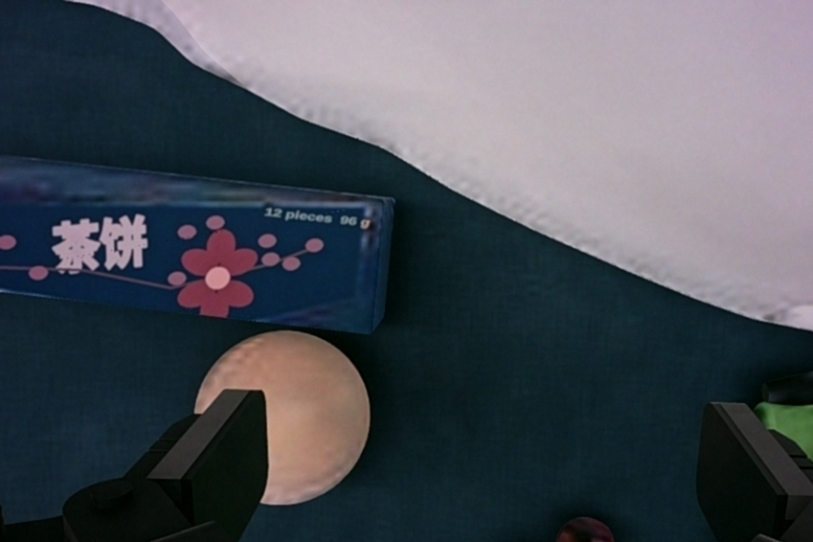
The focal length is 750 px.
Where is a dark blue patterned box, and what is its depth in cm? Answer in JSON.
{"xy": [274, 262], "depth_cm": 26.7}
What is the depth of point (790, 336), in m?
0.31
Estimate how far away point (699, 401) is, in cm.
31.0
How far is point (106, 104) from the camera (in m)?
0.29
